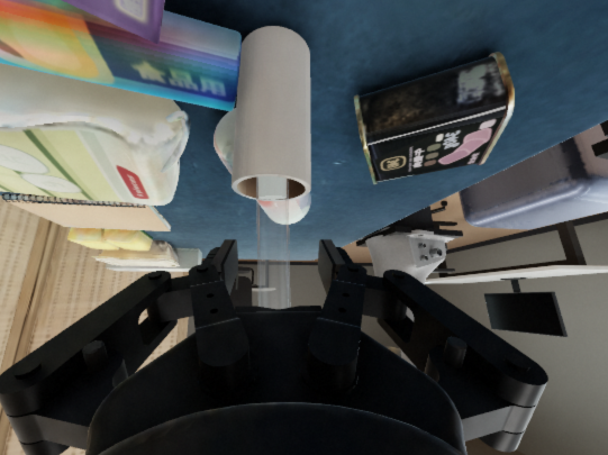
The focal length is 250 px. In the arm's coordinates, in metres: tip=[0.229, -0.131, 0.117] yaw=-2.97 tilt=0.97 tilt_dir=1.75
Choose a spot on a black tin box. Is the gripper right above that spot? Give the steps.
Black tin box: pixel (460, 121)
Spot straight below the gripper: (277, 198)
Gap right in the picture ≈ 0.123 m
Gap up in the picture ≈ 0.013 m
Picture right, in the arm's axes = (cos(yaw), sin(yaw)) = (cos(-2.97), sin(-2.97)) = (-0.985, -0.171)
Picture up, in the arm's axes = (-sin(yaw), cos(yaw)) = (0.171, -0.985)
Move = gap right × picture right + gap up × picture up = 0.123 × (-0.985, -0.171) + 0.013 × (0.171, -0.985) = (-0.119, -0.034) m
Target = tip + move = (0.229, -0.131) + (-0.119, -0.034) = (0.110, -0.165) m
Length of the move = √((-0.119)² + (-0.034)²) = 0.124 m
Lined up (within 0.02 m)? 0.124 ≥ 0.02, so no
